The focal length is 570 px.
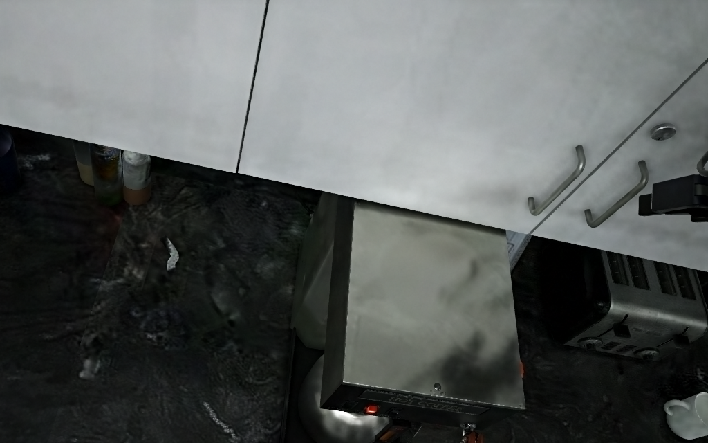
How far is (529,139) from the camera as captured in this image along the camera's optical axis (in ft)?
2.06

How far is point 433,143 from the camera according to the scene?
2.106 feet

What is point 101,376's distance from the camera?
0.97 metres

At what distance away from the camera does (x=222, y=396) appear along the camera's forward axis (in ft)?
3.29

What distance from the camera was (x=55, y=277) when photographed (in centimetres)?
103.4

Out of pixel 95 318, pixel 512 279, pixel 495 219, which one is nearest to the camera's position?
pixel 495 219

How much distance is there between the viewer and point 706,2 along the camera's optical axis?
1.571ft

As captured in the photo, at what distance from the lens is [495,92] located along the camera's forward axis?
22.60 inches

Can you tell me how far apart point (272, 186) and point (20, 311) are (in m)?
0.52

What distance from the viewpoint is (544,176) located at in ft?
2.23

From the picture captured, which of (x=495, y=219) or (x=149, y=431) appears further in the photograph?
(x=149, y=431)

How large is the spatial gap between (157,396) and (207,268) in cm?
25.8

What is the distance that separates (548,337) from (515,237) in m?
0.24

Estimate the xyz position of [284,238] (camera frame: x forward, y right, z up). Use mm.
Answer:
(1210, -147, -36)

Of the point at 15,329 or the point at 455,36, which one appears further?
the point at 15,329

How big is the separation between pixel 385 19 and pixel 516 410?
0.46 m

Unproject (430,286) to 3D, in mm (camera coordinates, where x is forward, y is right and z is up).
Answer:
(703, 94, -79)
